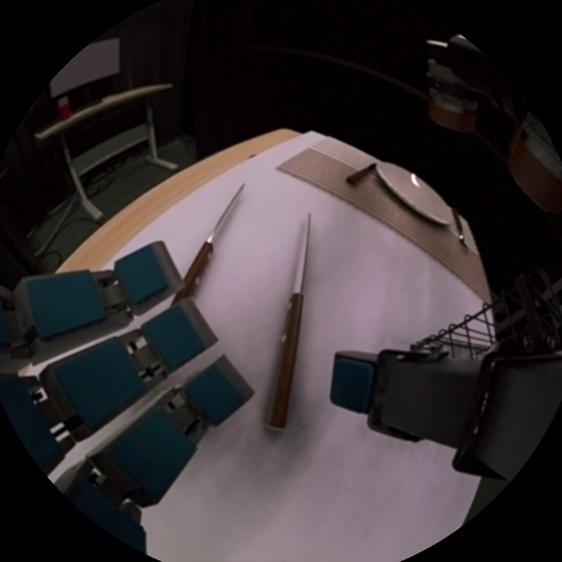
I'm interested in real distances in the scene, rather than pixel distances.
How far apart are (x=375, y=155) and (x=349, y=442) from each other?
1560 millimetres

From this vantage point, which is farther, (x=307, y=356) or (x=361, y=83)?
(x=361, y=83)

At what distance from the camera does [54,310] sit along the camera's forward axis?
41 mm

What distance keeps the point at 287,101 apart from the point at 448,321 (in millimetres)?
1668

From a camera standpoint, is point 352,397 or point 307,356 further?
point 307,356

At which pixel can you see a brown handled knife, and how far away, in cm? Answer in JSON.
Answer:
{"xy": [284, 394], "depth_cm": 11.9}

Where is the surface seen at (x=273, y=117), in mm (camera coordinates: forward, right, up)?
(1297, -58, 1275)

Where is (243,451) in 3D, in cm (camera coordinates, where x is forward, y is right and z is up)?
(10.6, -2.5, -11.4)

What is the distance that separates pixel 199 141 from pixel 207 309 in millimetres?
1767

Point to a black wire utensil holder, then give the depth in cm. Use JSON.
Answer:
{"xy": [517, 281], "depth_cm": 6.5}

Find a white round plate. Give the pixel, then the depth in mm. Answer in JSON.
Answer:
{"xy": [403, 187], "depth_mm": 366}

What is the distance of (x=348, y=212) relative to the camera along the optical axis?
0.268 meters

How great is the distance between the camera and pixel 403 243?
25.9cm

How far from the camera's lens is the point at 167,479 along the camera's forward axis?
4.1cm

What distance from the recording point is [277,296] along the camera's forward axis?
0.177m

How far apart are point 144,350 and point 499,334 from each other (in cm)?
76.7

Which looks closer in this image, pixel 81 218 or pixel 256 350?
pixel 256 350

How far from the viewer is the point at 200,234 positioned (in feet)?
0.649

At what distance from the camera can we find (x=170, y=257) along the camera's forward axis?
3.52 inches

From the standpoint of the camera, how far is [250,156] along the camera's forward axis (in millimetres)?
352
